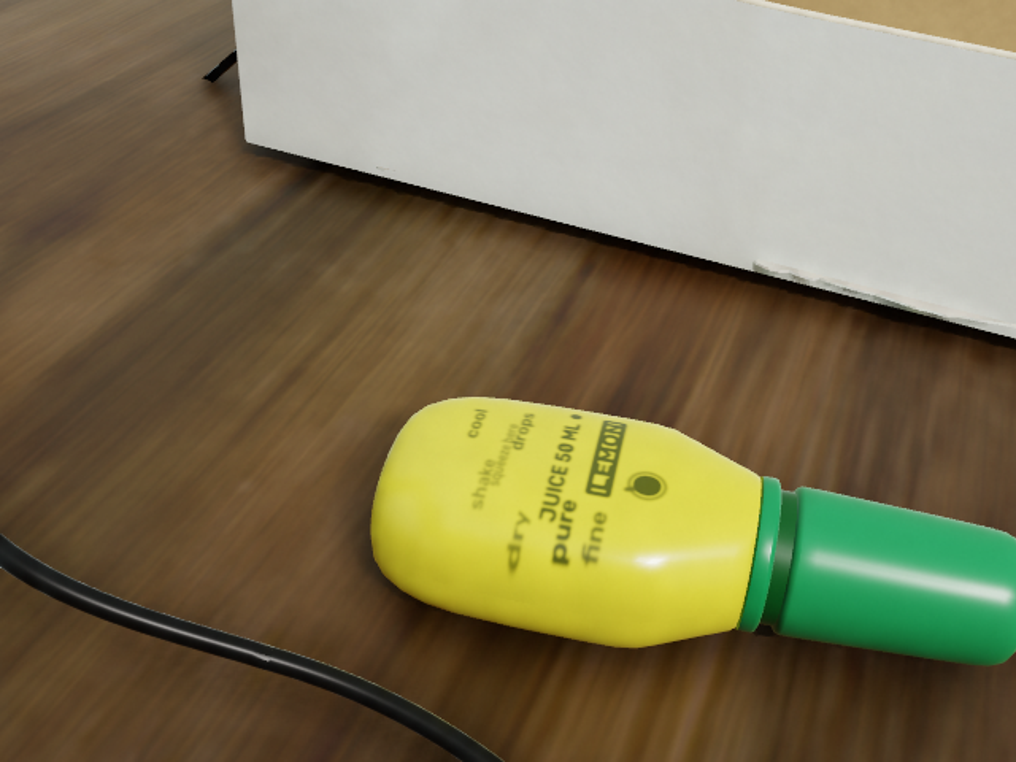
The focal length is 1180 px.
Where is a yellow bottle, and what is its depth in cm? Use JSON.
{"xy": [565, 505], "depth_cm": 17.0}
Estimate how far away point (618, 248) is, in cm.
28.0
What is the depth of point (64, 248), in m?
0.254
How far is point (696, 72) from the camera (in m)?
0.246
